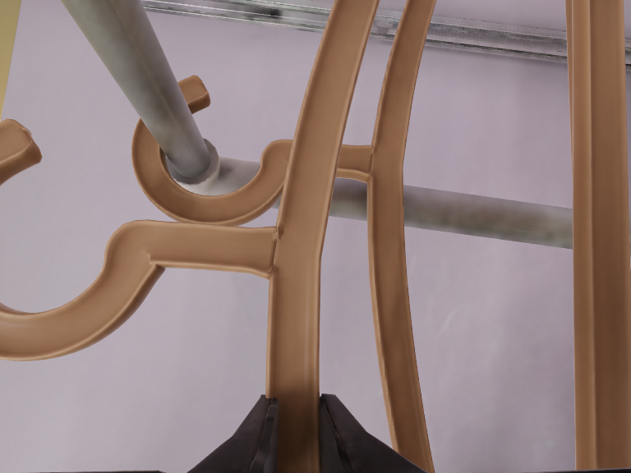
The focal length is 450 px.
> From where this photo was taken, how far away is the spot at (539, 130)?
65.0cm
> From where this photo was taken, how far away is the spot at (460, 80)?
65.4cm
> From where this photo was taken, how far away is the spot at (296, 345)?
13.8cm
